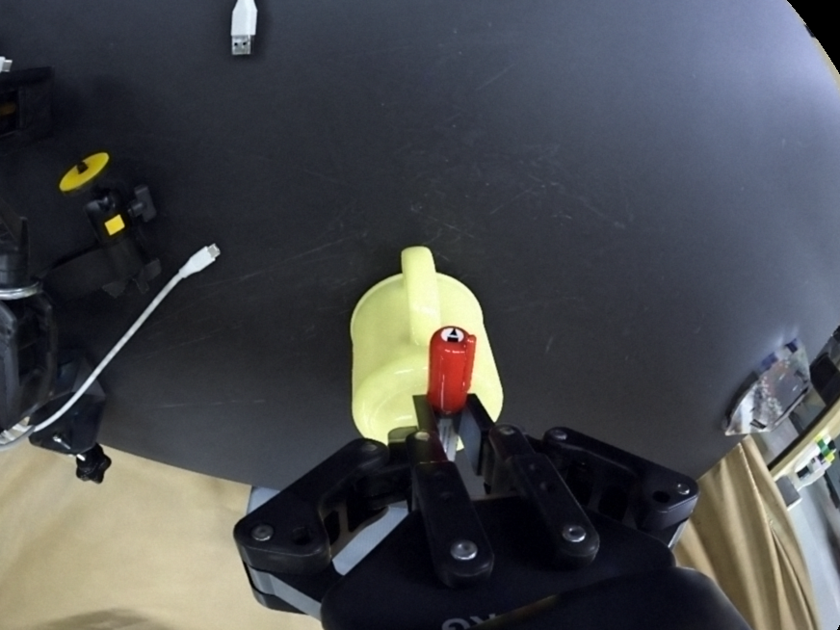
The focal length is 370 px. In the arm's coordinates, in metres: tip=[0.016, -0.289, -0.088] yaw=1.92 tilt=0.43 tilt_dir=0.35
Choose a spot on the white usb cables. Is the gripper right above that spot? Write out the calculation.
White usb cables: at (201, 259)
Going straight down, the gripper lands at: (441, 398)
Error right in the picture ≈ -0.145 m
Error up in the picture ≈ 0.034 m
Picture right, in the arm's axes = (cos(yaw), sin(yaw)) = (cos(1.92), sin(1.92)) = (-0.342, 0.940)
Picture up, in the arm's axes = (-sin(yaw), cos(yaw)) = (-0.940, -0.342)
Move = error right × picture right + error up × picture up = -0.145 × (-0.342, 0.940) + 0.034 × (-0.940, -0.342) = (0.018, -0.148) m
Target = tip + move = (0.016, -0.289) + (0.018, -0.148) = (0.034, -0.437) m
Distance to move = √(0.018² + (-0.148)²) = 0.149 m
Lined up (within 0.02 m)? 0.149 ≥ 0.02, so no
